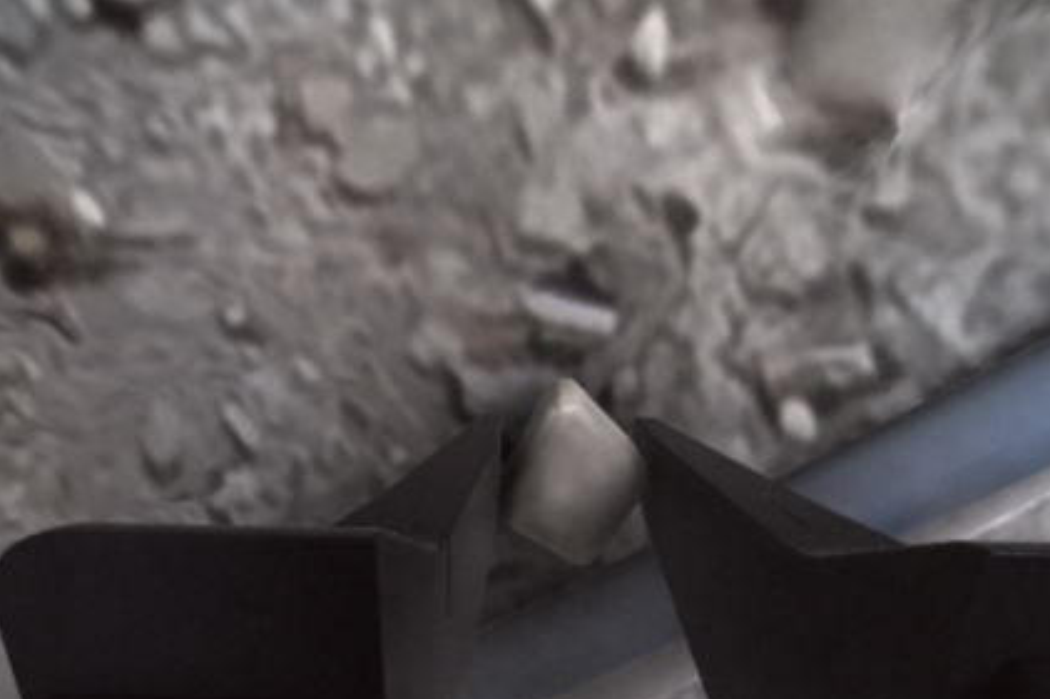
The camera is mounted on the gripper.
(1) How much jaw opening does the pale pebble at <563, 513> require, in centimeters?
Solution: Somewhere near 2.5 centimeters.
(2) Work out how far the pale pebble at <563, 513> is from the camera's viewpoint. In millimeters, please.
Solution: Maybe 96 millimeters.
